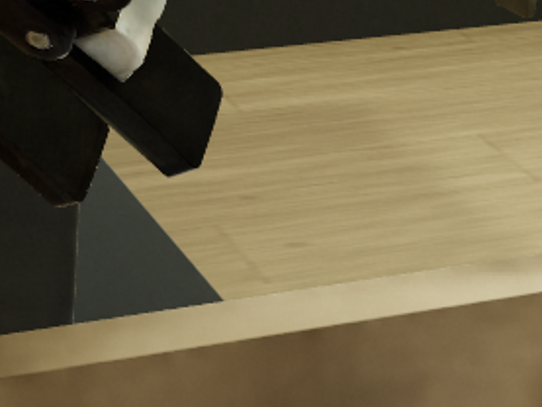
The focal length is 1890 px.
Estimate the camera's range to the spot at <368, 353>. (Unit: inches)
17.7
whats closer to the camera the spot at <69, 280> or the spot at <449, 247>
spot at <69, 280>
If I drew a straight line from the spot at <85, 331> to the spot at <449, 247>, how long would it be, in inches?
74.7
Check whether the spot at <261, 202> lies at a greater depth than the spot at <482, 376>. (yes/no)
yes
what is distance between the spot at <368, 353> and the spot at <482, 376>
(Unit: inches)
1.4
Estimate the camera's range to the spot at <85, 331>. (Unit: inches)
16.8
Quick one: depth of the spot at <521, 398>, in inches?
18.8
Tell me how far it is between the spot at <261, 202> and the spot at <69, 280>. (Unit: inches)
68.6
